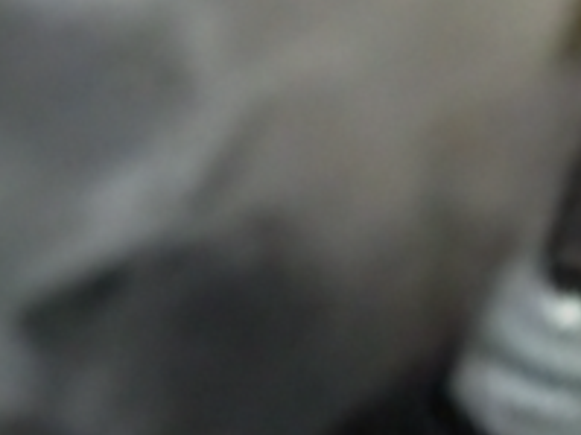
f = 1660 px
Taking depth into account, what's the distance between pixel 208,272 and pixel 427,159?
The actual distance between pixel 208,272 and pixel 427,159 is close to 22 millimetres.
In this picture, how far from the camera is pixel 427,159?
The camera depth at pixel 427,159 is 149 millimetres.
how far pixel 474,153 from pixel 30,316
The Euclidean distance from pixel 474,153 to pixel 30,316 measures 42 millimetres.
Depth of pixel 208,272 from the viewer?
Measured from the camera, pixel 208,272 is 148 millimetres away.
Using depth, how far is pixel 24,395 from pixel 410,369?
Taking depth into account, pixel 24,395 and pixel 410,369 are 35 millimetres apart.
